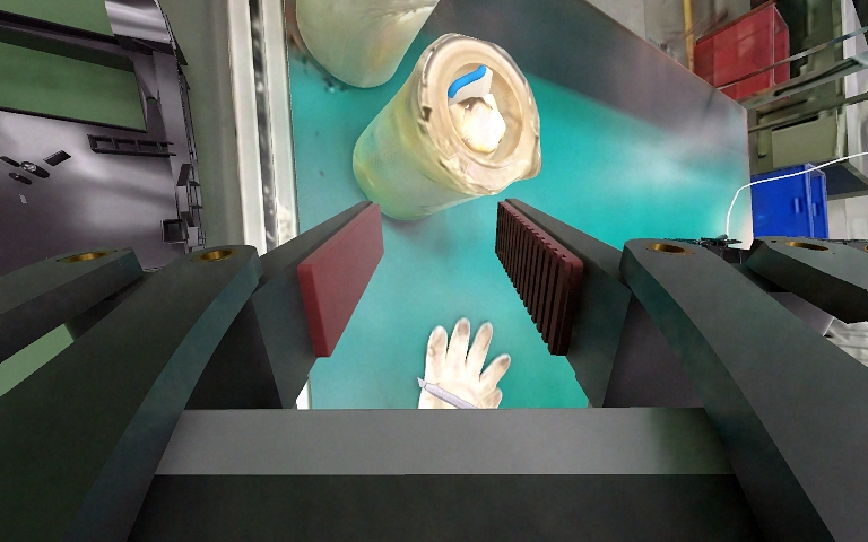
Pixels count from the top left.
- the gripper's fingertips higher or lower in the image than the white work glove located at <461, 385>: Higher.
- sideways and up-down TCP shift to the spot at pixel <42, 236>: 23.1 cm to the left, 1.7 cm down.
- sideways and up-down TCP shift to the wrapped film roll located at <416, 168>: 1.8 cm to the left, 1.5 cm up.
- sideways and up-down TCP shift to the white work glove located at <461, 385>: 3.2 cm to the right, 25.8 cm down.
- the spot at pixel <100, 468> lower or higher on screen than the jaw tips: Lower.
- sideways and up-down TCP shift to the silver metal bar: 1.2 cm to the right, 25.8 cm down.
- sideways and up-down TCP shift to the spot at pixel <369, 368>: 7.8 cm to the left, 20.1 cm down.
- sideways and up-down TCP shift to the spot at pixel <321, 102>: 12.6 cm to the left, 7.6 cm up.
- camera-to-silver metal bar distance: 37.6 cm.
